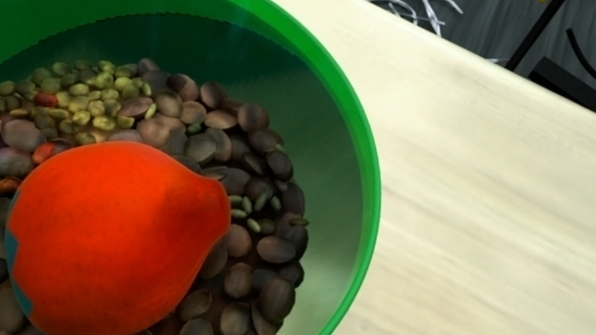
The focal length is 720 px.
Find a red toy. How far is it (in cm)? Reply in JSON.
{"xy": [143, 241], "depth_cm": 14.1}
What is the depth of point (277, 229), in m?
0.183
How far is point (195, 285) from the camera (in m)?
0.174
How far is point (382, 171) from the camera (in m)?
0.243
